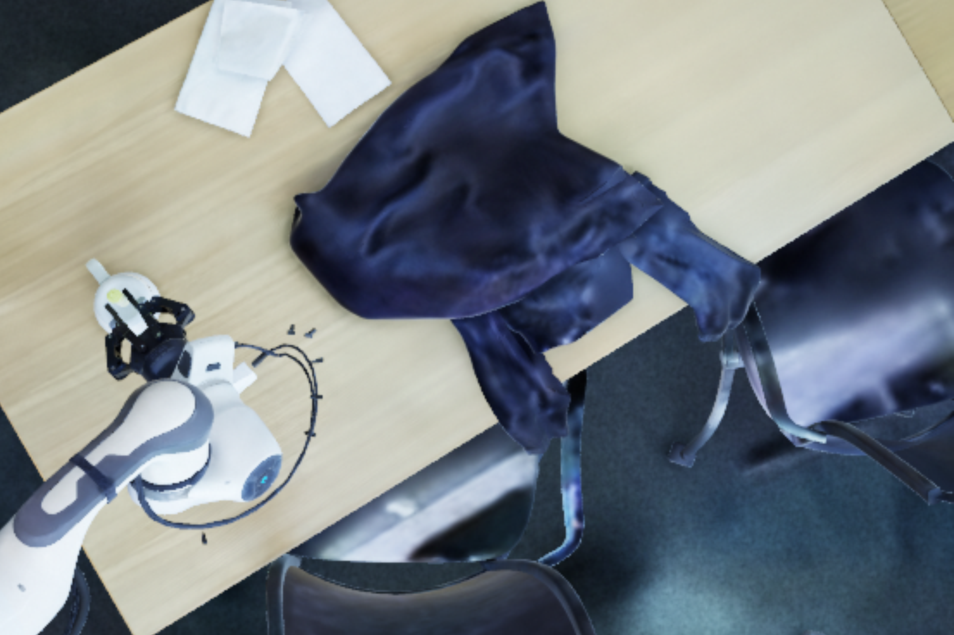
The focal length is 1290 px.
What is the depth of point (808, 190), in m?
2.013
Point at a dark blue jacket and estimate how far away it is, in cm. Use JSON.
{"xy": [523, 209], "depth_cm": 189.5}
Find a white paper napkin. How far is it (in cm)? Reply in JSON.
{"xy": [320, 68], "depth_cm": 193.7}
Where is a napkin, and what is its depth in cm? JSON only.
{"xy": [249, 25], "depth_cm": 190.2}
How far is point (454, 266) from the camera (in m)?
1.849
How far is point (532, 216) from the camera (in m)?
1.891
